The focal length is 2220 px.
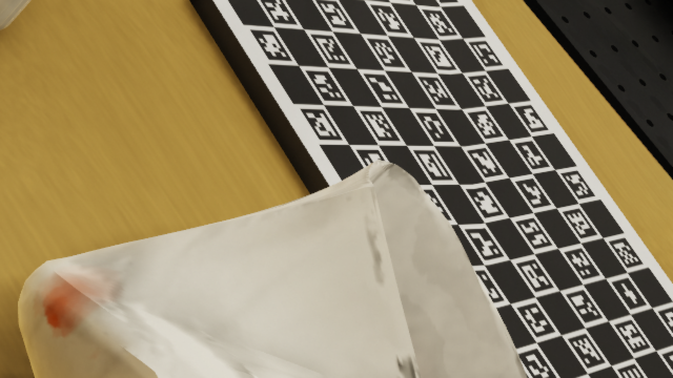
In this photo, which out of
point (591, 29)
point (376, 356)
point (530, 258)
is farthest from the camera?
point (591, 29)

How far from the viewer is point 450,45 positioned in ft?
3.369

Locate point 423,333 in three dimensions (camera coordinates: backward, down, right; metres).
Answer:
(-0.771, 0.050, 0.030)

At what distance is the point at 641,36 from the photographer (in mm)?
1289

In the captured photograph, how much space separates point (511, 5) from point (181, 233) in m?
0.484

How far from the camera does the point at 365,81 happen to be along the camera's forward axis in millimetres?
953

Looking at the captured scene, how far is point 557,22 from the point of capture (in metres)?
1.235

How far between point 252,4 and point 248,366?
12.80 inches

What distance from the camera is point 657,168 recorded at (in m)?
1.112

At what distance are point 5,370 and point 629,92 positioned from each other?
1.977ft

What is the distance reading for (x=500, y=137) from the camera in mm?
1000

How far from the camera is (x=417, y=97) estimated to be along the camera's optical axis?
0.974 metres

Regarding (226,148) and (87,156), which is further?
(226,148)

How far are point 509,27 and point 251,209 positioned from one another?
293 mm

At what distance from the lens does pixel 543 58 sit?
1.109m

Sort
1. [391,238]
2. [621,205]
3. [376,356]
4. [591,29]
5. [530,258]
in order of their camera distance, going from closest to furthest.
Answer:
[376,356], [391,238], [530,258], [621,205], [591,29]

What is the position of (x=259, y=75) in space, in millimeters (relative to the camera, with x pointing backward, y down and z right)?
(-900, -46, -31)

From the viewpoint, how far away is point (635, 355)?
95.1 centimetres

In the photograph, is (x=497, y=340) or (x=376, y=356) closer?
(x=376, y=356)

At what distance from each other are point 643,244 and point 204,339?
423 mm

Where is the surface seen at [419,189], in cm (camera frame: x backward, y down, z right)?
(-74.9, 0.0, 2.8)

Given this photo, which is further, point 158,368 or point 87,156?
point 87,156

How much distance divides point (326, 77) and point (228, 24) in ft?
0.167
